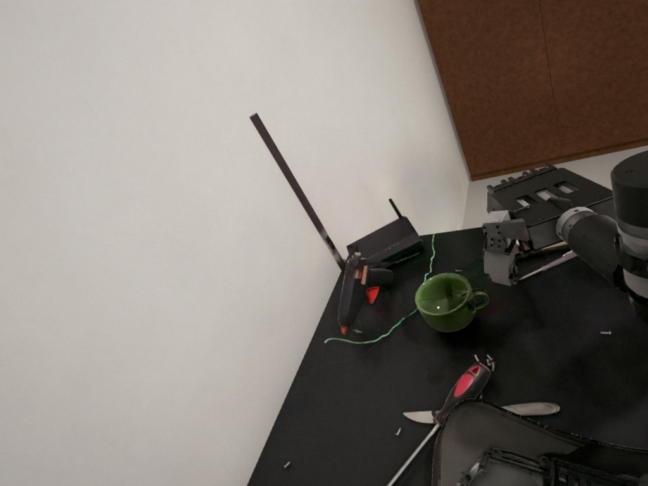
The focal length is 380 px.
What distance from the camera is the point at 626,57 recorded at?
1.750 metres

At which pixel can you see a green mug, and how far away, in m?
(435, 299), 0.708 m

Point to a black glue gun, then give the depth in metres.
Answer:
[355, 284], 0.735 metres

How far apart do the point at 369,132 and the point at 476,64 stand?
111.3 cm

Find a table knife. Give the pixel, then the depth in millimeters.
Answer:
(547,407), 507 millimeters

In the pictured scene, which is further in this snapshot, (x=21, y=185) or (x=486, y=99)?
(x=486, y=99)

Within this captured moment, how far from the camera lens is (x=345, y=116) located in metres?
1.131

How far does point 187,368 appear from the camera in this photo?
582 millimetres

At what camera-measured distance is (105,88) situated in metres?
0.531

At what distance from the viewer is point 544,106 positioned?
2.000m

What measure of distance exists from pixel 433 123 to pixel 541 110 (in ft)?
1.991

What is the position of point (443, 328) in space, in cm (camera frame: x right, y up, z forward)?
(20.2, -14.3, 63.9)

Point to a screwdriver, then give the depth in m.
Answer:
(472, 388), 0.546 m

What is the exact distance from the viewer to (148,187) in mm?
566

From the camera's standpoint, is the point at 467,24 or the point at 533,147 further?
the point at 533,147

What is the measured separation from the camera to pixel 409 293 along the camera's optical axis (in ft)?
2.579

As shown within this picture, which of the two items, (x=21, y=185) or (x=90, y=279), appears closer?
(x=21, y=185)

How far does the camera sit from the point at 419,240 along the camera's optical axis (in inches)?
34.11

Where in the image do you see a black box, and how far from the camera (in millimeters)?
(398,243), 880 millimeters

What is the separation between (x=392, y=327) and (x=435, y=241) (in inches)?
9.81

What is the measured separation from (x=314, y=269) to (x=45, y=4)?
0.645 m

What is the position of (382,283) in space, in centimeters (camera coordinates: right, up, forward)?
(12.3, -8.6, 80.0)
